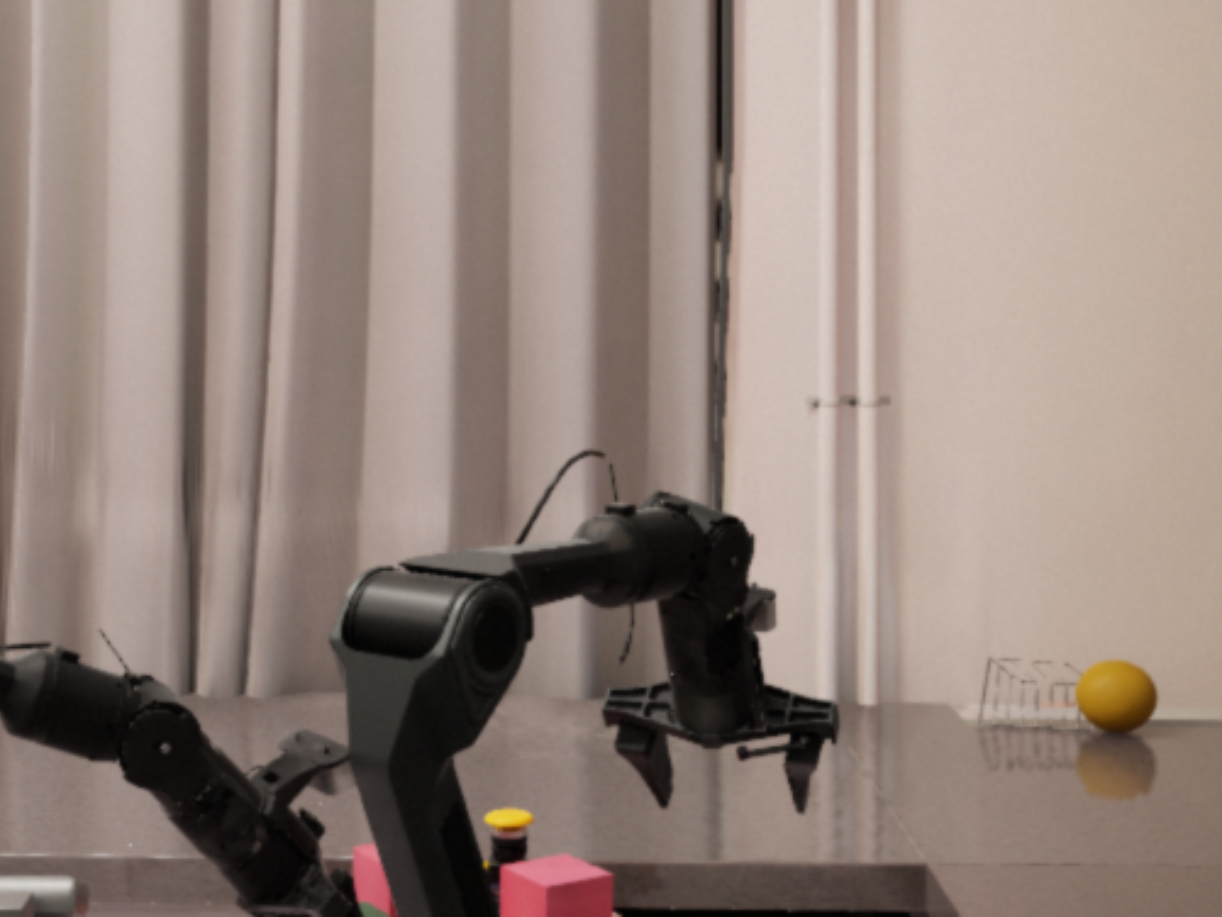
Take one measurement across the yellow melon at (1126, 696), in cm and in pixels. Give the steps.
Actual span ≈ 8.2 cm
Opposite edges: (1076, 696), (1158, 696)
Apparent span = 1158 - 1076 = 82 px
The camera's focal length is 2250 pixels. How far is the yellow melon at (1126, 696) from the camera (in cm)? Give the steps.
Distance from the camera = focal length * actual span / apparent span = 2250 * 8.2 / 82 = 225.0 cm
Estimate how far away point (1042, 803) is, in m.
2.073
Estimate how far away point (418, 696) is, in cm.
122.1
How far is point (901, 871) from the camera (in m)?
1.883
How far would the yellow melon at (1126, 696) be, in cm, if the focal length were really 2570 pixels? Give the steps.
Distance from the camera = focal length * actual span / apparent span = 2570 * 8.2 / 82 = 257.0 cm
